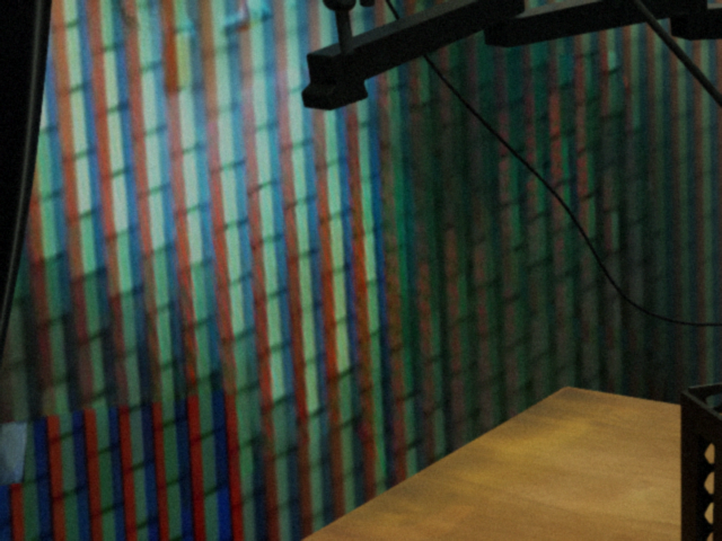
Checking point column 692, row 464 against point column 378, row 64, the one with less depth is point column 692, row 464.
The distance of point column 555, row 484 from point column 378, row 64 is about 0.34 metres.
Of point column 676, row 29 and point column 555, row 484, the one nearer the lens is point column 555, row 484.
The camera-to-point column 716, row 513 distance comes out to 1.34 metres.
